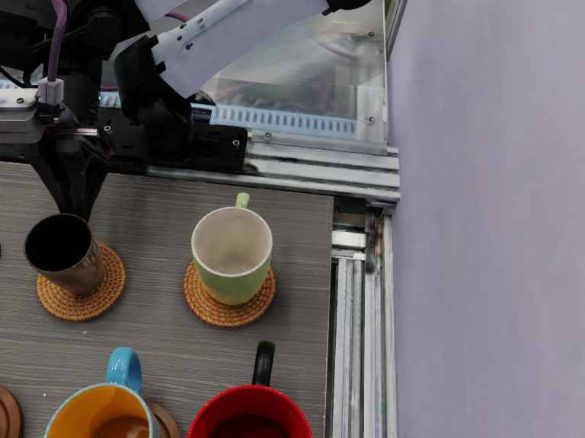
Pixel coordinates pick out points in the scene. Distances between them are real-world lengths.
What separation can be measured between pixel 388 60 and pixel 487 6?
1.445 feet

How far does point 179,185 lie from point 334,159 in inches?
8.48

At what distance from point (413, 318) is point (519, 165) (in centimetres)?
26.9

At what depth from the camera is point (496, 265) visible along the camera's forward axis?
39.5 centimetres

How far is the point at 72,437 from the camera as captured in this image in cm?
47.2

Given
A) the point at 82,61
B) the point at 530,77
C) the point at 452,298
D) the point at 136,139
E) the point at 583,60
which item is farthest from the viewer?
the point at 136,139

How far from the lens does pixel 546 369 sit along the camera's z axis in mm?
312

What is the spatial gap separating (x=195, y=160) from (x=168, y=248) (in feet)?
0.42

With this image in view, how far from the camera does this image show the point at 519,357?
347 mm

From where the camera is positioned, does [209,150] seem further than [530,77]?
Yes

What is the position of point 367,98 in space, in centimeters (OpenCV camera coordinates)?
(11.4, -18.3, 80.4)

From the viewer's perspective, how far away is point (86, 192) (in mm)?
573

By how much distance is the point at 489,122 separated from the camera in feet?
1.43

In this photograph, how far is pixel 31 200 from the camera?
66.8cm

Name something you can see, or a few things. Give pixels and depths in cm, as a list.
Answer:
- light green cup (230,235): 60.0 cm
- small dark brown cup (72,239): 58.6 cm

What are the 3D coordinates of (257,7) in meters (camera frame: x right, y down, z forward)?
(-0.037, -0.222, 0.554)

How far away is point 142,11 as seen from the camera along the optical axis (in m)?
0.51

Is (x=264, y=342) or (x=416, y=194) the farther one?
(x=416, y=194)
